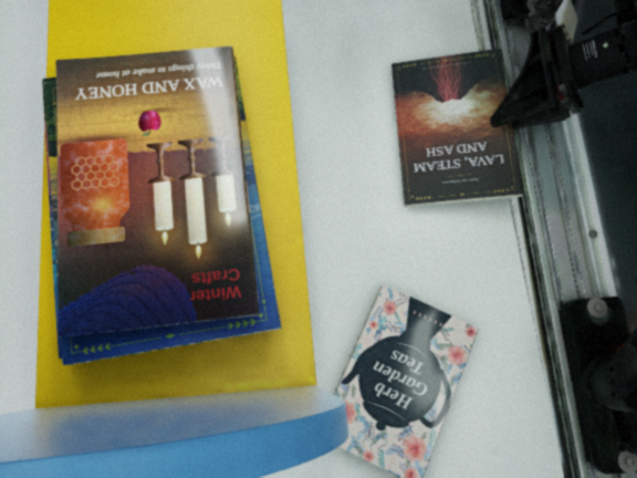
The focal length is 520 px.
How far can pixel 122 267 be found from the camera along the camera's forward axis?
0.333 meters

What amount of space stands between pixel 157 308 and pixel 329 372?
35.9 cm

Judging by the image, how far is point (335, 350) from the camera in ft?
2.140

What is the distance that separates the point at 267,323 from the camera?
1.129 ft

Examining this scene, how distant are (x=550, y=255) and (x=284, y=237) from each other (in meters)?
0.460

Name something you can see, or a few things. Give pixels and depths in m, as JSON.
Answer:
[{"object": "dark brown book", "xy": [438, 156], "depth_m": 0.701}]

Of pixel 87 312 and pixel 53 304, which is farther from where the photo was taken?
pixel 53 304

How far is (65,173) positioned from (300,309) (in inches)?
7.55

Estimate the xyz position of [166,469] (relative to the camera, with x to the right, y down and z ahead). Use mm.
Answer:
(-35, 53, 117)

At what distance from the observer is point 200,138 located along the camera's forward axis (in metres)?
0.359

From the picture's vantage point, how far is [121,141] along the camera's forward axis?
0.354 meters

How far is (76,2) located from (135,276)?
26.4 centimetres

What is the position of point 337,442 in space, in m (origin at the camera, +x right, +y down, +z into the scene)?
(0.006, 0.067, 0.170)

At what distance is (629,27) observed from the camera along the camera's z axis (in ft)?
2.020

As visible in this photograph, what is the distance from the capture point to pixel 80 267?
33.0 cm

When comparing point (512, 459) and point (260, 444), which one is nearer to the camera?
point (260, 444)

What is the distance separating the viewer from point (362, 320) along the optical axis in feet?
2.177

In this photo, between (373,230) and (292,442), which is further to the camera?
(373,230)
